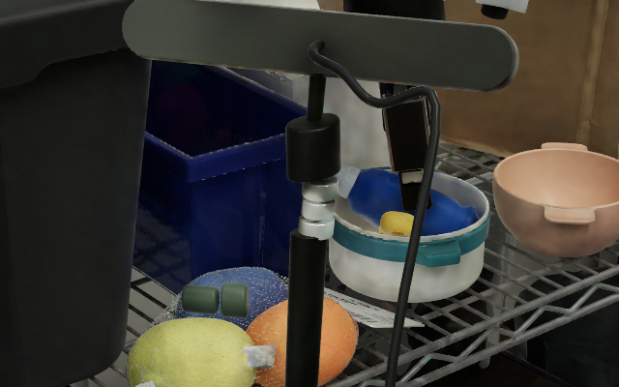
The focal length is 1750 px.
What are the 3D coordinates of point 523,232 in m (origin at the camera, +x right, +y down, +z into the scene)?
(0.170, 0.031, 1.386)

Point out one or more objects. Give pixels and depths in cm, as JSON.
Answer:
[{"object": "pink bowl", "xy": [548, 194], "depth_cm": 147.0}]

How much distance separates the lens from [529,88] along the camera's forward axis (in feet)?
5.093

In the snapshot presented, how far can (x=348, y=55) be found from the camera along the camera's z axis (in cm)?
75.3

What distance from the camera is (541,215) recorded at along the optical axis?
1.366 metres

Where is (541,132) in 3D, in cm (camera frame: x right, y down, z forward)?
(20.6, -5.5, 155.5)

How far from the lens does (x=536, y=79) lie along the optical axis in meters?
1.546

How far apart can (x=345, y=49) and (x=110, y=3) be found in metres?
0.347

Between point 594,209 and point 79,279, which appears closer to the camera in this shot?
point 79,279

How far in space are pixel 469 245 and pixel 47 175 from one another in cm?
35.1

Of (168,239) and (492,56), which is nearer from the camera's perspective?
(492,56)

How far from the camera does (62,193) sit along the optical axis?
112.9 centimetres

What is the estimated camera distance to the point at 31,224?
1125mm

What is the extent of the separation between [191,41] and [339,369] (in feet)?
1.569

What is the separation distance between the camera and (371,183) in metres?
1.342

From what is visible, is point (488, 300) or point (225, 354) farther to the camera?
point (488, 300)

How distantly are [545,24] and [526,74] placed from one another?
48mm

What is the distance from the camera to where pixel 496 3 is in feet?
4.024
